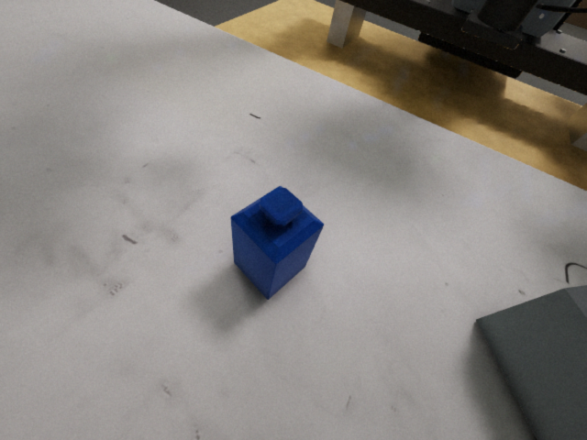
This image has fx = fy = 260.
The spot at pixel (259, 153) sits 31.1 cm from the camera.
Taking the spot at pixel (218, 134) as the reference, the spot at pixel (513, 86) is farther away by 27.3 cm.
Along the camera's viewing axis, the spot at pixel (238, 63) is 41.9 cm out.
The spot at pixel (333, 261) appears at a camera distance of 24.6 cm.
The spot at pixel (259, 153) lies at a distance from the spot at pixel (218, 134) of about 5.6 cm.
